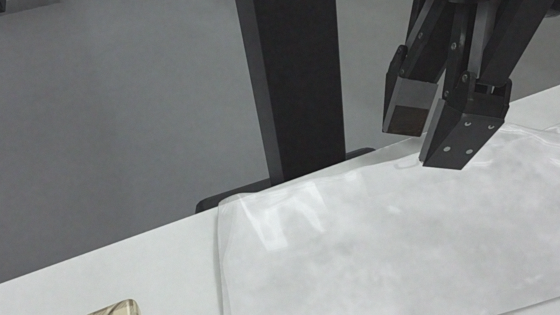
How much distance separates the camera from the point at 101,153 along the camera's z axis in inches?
77.49

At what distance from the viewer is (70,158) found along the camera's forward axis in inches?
77.66

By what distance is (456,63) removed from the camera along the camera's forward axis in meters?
0.227

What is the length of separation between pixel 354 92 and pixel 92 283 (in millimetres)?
1945

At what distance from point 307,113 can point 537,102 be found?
55.1cm

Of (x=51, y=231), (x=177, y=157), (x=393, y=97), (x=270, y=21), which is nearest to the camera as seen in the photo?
(x=393, y=97)

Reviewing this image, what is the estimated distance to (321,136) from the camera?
0.902m

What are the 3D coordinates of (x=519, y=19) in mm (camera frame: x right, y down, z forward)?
(110, -63, 199)

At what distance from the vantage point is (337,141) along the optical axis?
3.026 ft

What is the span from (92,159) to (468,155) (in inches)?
76.38

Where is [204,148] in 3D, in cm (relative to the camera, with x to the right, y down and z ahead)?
(-32.8, -4.1, 187.6)

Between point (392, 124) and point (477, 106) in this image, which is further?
point (392, 124)

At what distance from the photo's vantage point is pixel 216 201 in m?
1.195

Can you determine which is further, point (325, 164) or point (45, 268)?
point (325, 164)

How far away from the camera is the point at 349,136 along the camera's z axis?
1783 mm

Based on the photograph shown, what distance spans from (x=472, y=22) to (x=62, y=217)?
1.685 meters

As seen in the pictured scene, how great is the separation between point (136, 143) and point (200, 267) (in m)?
1.863

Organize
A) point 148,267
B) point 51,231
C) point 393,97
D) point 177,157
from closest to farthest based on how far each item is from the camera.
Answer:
point 148,267
point 393,97
point 51,231
point 177,157

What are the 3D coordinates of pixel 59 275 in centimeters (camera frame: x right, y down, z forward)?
(-12.8, 6.9, 25.3)

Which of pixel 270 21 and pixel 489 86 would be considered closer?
pixel 489 86

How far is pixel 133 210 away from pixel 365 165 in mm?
1432

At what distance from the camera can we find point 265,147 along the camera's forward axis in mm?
1045

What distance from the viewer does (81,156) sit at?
6.458ft
